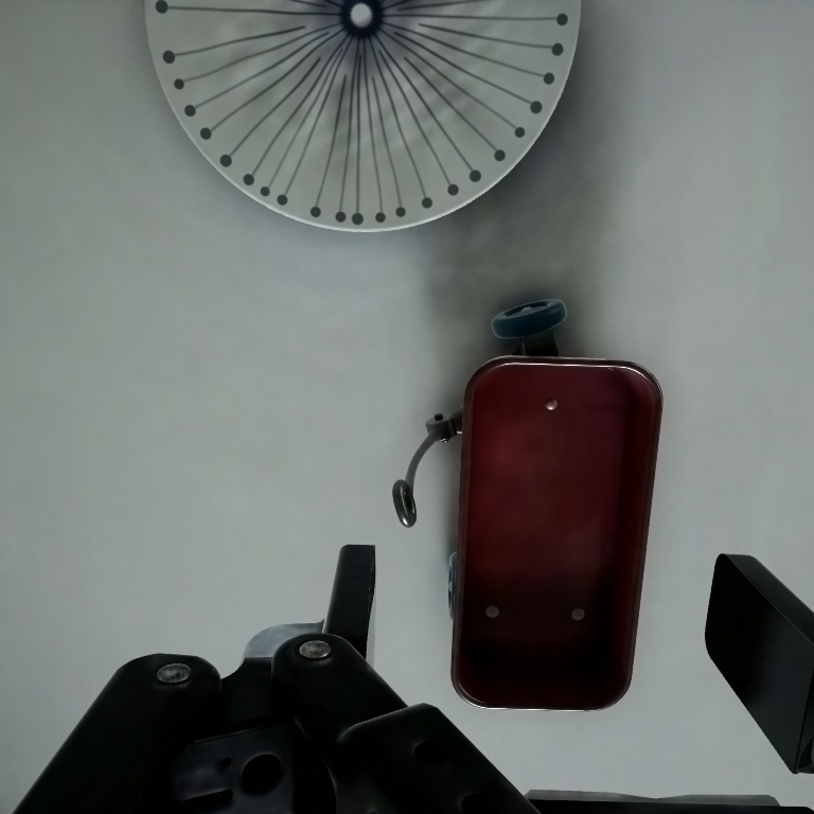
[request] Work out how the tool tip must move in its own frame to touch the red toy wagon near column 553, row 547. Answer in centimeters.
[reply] 1.5 centimetres right, then 2.0 centimetres down, then 6.1 centimetres forward.
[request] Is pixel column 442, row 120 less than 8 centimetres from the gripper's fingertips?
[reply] No.
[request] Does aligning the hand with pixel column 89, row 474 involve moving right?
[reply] No.
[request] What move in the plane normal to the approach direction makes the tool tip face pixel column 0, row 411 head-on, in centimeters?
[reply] 15.1 centimetres left, then 1.3 centimetres up.
